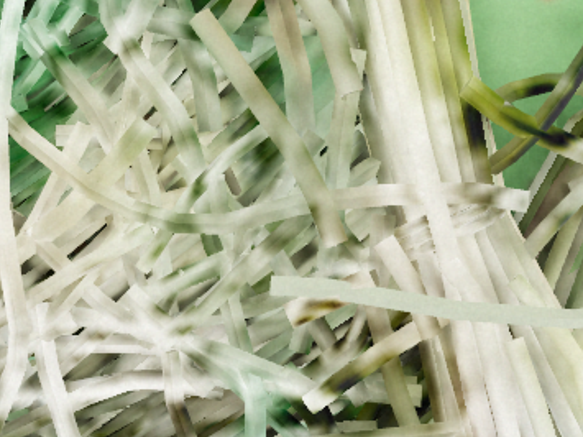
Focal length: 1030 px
Give the 3D distance separating pixel (214, 418) and pixel (135, 142). I need it in centimetres. 5.4 cm
what is distance between pixel (235, 17) and pixel (12, 36)
I need it in centimetres. 3.8 cm
How far is it from pixel (28, 43) over to pixel (9, 403) (centimetres)? 6.2 cm
camera to pixel (9, 403) distance pls
I need it in centimetres. 16.9 cm
Depth estimate for pixel (12, 36), please. I need it in centimetres. 17.9 cm
What's the z-distance of pixel (135, 142) from the camera (centimetres)? 17.6 cm
Tell me if pixel (199, 409) is nearer to the camera than 11 cm. no
